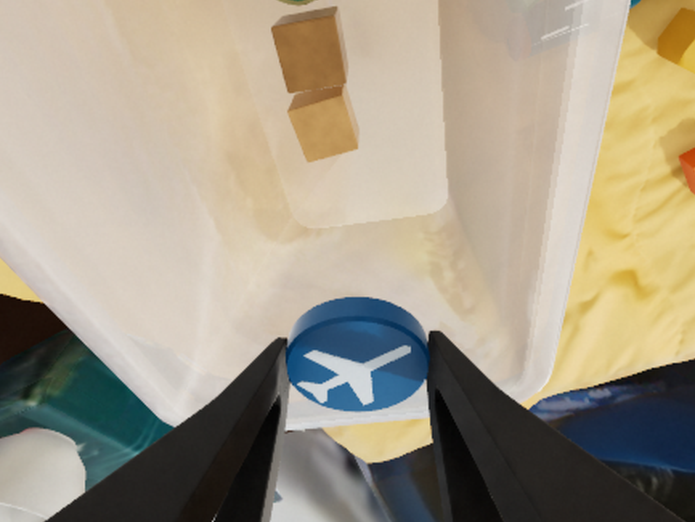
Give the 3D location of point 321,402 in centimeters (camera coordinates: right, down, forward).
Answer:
(-0.7, 4.1, 11.8)

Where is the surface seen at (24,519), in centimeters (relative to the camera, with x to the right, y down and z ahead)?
(-26.6, 21.4, 34.5)

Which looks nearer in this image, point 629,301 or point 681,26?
point 681,26

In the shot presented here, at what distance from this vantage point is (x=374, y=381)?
0.112 metres

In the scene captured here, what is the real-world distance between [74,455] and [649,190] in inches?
18.81

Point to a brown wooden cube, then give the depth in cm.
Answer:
[331,106], 20.4 cm

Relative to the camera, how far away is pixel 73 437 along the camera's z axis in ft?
1.144

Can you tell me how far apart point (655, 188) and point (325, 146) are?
22.4 centimetres

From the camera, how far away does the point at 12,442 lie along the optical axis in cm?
31.3

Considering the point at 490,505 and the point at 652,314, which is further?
the point at 652,314

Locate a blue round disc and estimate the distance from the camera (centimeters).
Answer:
[379,341], 10.2 centimeters

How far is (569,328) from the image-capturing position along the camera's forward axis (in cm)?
35.1

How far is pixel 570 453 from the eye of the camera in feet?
0.185

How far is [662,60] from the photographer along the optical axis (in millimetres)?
214

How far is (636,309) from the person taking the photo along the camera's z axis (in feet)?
1.094

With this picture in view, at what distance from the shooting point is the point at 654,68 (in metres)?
0.217

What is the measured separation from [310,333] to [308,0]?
0.164 meters

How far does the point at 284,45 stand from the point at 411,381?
6.28 inches

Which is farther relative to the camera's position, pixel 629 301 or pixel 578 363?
pixel 578 363
